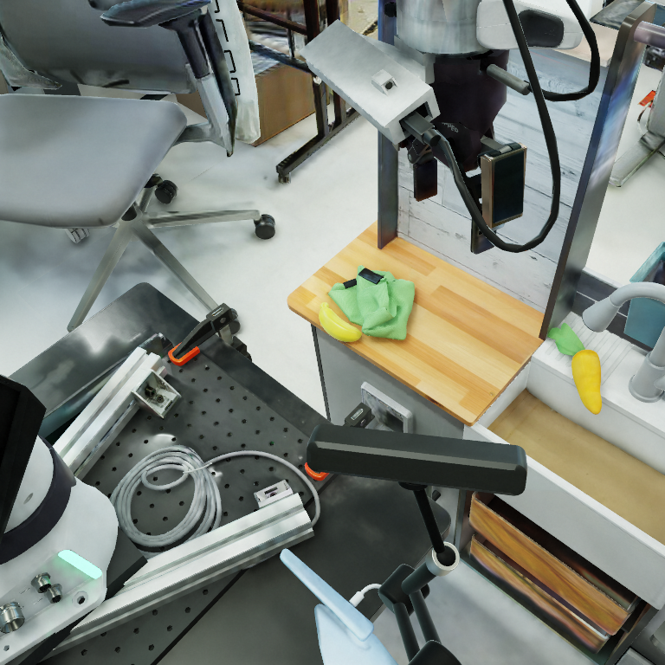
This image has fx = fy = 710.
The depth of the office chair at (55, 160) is 184.6 cm.
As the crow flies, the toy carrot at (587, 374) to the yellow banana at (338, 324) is 38.9 cm.
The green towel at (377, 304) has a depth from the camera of 116.2 cm.
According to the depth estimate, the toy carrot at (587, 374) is 105.1 cm from the camera.
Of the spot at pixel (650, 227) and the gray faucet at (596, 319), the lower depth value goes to the gray faucet at (596, 319).
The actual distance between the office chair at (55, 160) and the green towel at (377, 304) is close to 112.1 cm.
